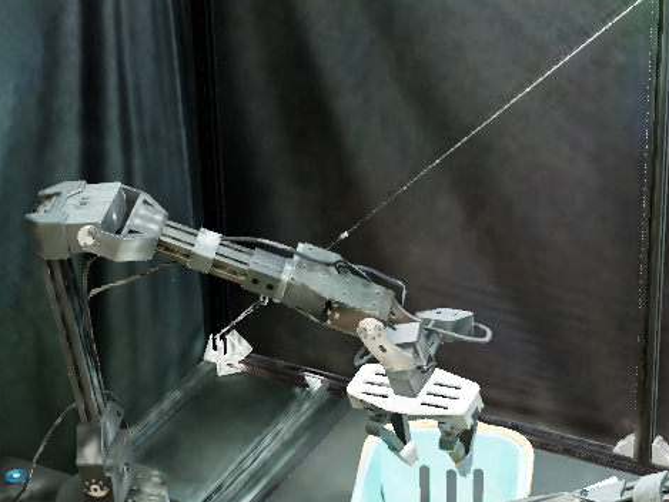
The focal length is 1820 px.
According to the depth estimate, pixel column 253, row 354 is 2.43 m from the camera.
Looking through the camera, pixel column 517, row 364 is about 2.23 m away.
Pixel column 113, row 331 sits 2.22 m from the camera.
